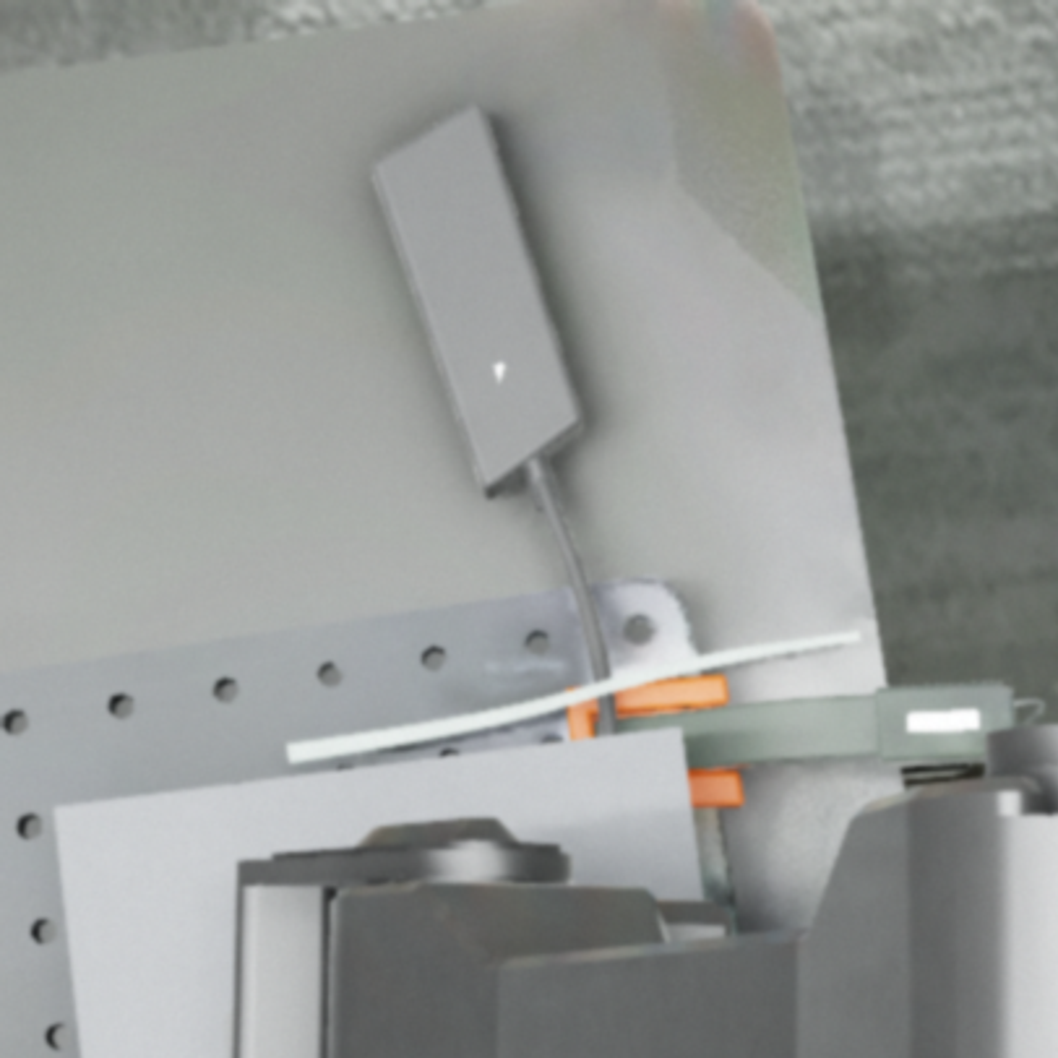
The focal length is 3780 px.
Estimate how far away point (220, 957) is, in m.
0.834
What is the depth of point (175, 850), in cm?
83.6
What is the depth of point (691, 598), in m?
0.937
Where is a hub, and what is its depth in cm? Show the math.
Location: (467, 272)
Edges: (424, 130), (533, 458)
Apparent size = sqrt((533 - 424)^2 + (458 - 130)^2) = 346 px
True size: about 8.6 cm
Distance = focal length * true size / apparent size = 3780 * 8.6 / 346 = 94.0 cm
